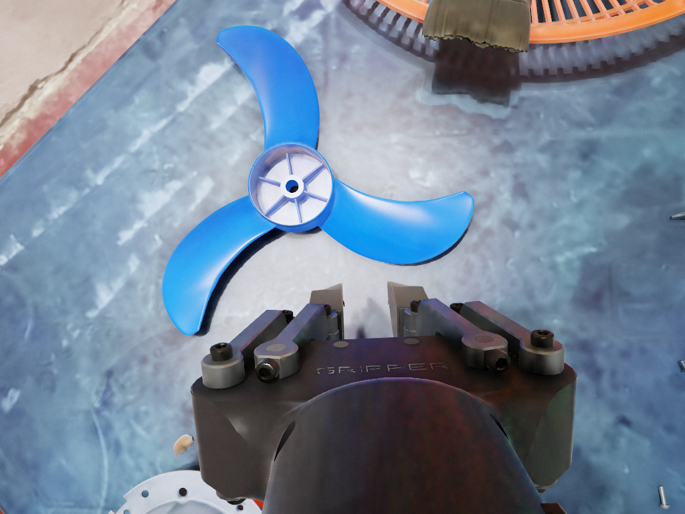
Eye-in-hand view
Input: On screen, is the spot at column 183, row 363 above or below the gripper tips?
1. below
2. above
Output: 1. below
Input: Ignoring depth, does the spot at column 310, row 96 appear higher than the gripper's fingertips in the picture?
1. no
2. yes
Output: 2. yes
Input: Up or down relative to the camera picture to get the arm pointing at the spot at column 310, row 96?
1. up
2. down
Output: 1. up
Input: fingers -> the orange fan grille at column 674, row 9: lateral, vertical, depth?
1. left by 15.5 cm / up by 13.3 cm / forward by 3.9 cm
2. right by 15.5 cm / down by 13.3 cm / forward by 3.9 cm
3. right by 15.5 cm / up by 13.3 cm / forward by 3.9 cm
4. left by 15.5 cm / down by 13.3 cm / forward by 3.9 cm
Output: 3. right by 15.5 cm / up by 13.3 cm / forward by 3.9 cm
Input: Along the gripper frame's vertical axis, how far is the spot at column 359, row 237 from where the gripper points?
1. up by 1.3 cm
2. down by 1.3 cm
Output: 1. up by 1.3 cm
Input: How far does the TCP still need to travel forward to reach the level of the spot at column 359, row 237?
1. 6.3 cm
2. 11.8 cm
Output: 1. 6.3 cm
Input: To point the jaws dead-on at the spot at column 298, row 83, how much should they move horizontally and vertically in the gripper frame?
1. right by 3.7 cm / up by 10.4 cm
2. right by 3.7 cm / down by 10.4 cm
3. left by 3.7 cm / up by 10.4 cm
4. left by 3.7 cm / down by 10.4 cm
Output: 3. left by 3.7 cm / up by 10.4 cm
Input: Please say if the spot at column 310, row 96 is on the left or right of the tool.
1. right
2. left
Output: 2. left
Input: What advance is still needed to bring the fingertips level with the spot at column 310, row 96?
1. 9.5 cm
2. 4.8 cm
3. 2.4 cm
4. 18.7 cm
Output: 1. 9.5 cm
